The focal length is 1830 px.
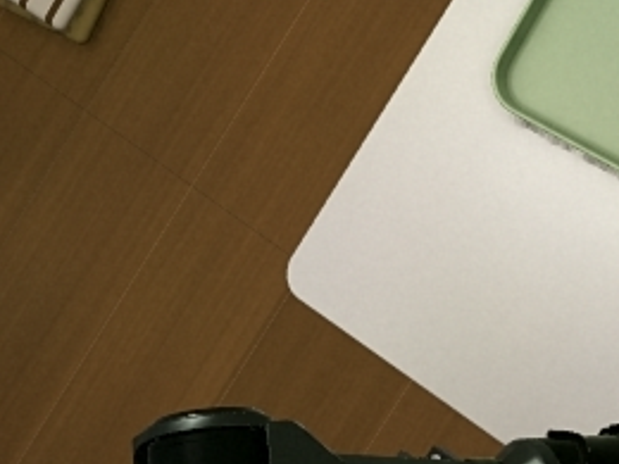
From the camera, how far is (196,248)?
2.326 m

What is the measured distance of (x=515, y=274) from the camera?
1330 mm

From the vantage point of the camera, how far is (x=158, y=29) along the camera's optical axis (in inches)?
94.92

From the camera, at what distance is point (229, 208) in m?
2.315

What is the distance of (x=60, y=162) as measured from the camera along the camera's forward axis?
244.0cm

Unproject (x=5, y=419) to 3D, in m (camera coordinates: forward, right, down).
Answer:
(2.404, -0.395, 0.245)

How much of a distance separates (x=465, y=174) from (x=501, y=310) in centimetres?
10.8

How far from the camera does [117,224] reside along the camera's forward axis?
2.384m

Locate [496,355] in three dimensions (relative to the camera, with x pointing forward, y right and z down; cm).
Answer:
(132.5, 13.6, 9.0)

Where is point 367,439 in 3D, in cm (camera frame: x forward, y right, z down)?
(217.6, 7.0, 24.7)

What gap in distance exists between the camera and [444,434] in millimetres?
2134

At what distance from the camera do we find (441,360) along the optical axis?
134.3 cm

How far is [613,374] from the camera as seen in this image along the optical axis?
1284mm

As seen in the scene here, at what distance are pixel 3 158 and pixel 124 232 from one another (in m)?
0.224

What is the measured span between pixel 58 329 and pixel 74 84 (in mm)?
329

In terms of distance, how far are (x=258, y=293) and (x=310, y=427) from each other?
18.4cm
